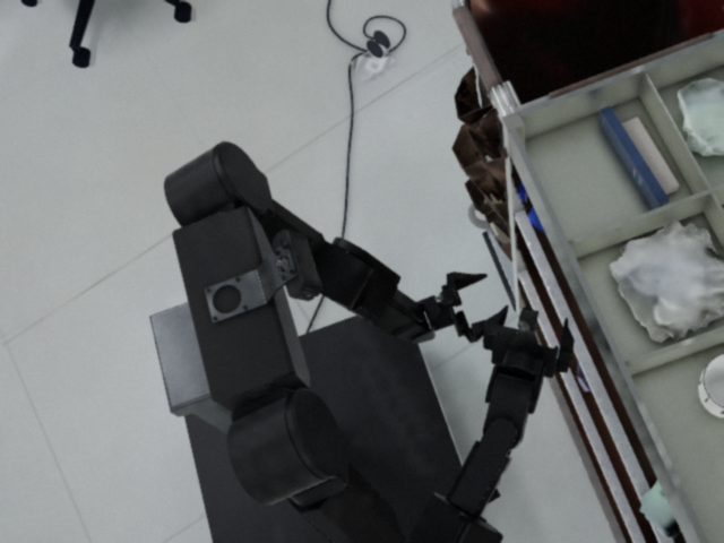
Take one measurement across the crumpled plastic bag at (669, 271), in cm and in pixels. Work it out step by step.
Physical size ≈ 15.0 cm
Edge pixels: (651, 235), (698, 328)
Size in the image = √((698 − 651)² + (328 − 235)²) = 104 px
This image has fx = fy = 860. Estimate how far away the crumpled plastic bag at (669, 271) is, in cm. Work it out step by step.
Distance = focal length × physical size / size in the image = 860 × 15.0 / 104 = 124.0 cm
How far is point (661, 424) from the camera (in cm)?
118.9
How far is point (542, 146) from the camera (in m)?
1.381
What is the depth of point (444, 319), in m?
1.809
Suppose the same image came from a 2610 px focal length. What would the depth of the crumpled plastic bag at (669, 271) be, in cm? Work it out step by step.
Distance = focal length × physical size / size in the image = 2610 × 15.0 / 104 = 376.4 cm
